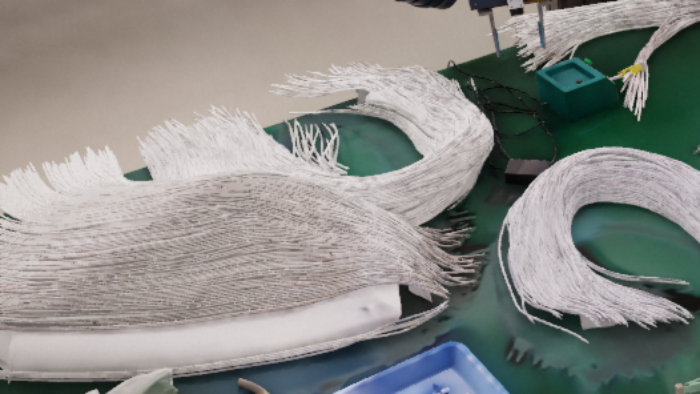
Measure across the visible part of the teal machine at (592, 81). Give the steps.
Actual size: about 10.6 cm
Opposite edges: (584, 58), (602, 111)
Size in pixels = sqrt((602 - 584)^2 + (111 - 58)^2) = 56 px
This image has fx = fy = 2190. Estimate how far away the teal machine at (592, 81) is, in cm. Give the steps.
Depth = focal length * actual size / size in pixels = 2190 * 10.6 / 56 = 414.5 cm
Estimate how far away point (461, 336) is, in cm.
350.2
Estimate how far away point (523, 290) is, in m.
3.547
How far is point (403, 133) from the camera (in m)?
4.005
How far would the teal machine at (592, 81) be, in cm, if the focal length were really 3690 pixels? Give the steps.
Depth = focal length * actual size / size in pixels = 3690 * 10.6 / 56 = 698.5 cm
